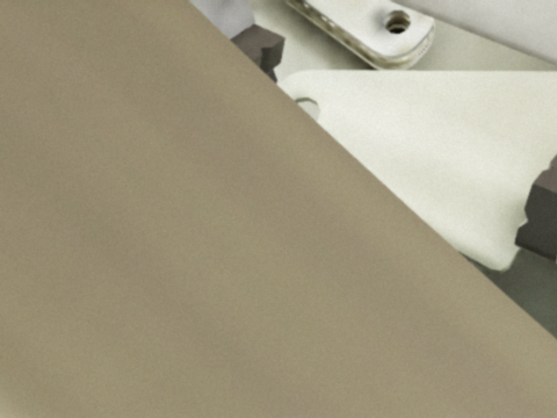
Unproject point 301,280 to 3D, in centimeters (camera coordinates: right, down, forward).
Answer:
(0.2, 0.7, 15.6)

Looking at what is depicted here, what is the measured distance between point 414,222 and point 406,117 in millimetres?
179

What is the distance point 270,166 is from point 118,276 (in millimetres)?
24

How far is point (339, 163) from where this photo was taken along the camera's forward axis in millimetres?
166

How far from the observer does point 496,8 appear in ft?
0.945

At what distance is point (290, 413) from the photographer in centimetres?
14.7

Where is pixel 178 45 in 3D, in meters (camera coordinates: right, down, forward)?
(-0.010, -0.017, 0.162)

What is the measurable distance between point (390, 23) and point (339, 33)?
0.015m

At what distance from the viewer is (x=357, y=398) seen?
5.96 inches

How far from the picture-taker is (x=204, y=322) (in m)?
0.147

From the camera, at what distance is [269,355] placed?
5.87 inches

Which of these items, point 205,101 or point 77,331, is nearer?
point 77,331

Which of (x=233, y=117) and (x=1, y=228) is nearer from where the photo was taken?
(x=1, y=228)

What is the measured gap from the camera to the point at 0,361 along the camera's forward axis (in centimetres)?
13.4

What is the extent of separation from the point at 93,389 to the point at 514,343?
50 millimetres

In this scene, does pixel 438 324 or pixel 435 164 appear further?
pixel 435 164

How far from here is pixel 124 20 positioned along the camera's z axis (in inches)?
6.28

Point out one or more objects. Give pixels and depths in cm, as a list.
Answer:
- plate [382, 67]: 43.7 cm
